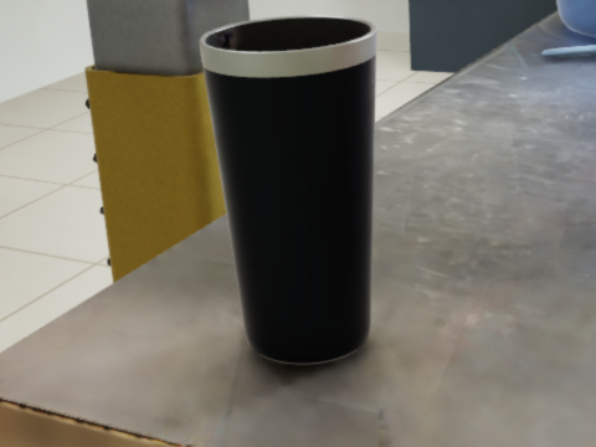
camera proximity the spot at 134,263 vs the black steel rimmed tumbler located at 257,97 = black steel rimmed tumbler located at 257,97
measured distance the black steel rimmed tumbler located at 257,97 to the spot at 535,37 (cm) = 82.2
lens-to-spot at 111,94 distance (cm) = 131.8
